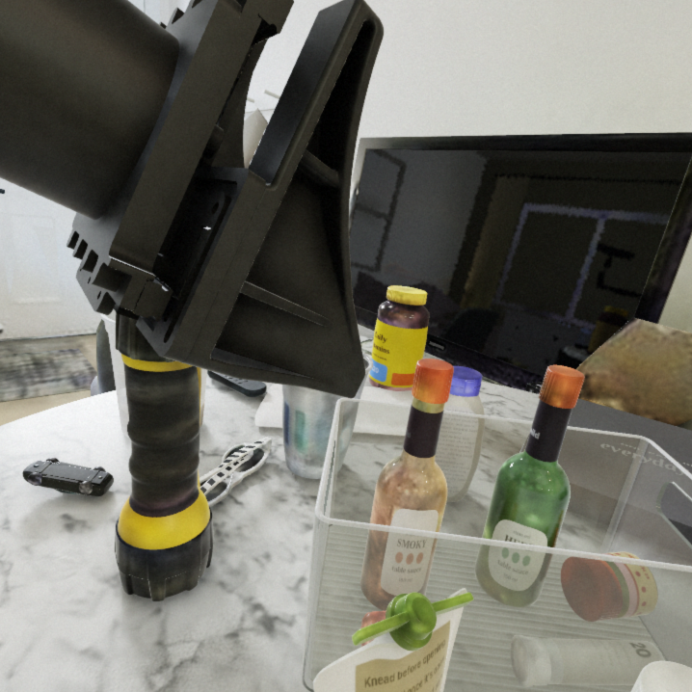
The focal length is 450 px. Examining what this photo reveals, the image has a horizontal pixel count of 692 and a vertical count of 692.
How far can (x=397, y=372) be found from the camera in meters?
0.69

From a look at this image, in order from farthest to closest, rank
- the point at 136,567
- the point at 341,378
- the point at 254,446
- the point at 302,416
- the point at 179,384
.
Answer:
the point at 254,446, the point at 302,416, the point at 136,567, the point at 179,384, the point at 341,378

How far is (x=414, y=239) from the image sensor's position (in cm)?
130.7

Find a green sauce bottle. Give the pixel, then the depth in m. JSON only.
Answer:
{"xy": [529, 510], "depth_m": 0.304}

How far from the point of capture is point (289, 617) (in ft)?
1.01

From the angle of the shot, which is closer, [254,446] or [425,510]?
[425,510]

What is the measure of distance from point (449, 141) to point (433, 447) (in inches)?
44.41

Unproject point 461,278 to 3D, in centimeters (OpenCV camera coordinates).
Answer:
(30.7, -18.0, 119.4)

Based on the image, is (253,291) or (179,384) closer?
(253,291)

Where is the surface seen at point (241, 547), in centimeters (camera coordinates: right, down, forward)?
(-8.5, 16.5, 36.5)

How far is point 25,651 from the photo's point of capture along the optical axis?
270mm

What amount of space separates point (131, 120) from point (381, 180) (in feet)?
4.52

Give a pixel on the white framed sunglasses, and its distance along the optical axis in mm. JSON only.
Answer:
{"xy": [215, 489], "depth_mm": 428}

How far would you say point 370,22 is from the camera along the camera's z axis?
0.366 feet

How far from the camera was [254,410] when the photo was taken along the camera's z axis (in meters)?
0.60

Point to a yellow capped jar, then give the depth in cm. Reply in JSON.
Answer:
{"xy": [397, 332], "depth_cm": 66.9}

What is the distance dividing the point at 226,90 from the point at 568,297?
1.02 metres

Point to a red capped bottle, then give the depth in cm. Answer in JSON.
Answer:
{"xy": [402, 504], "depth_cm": 28.7}

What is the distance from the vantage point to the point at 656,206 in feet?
2.83

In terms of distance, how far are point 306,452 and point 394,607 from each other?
0.27 m

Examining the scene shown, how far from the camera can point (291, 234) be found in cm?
13.6
